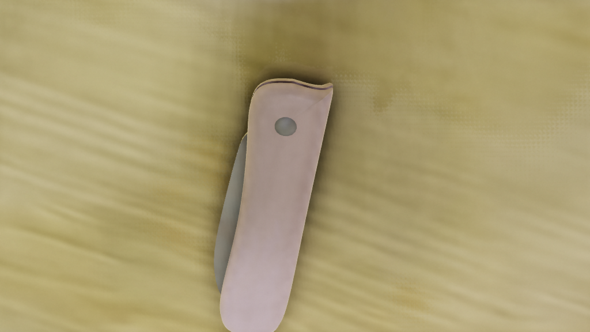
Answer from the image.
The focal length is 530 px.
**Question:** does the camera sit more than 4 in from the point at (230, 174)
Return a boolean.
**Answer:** true

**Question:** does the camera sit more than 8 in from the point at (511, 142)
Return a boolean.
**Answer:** false

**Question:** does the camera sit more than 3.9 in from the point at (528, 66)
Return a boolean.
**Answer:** true

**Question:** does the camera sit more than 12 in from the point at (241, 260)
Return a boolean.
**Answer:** false

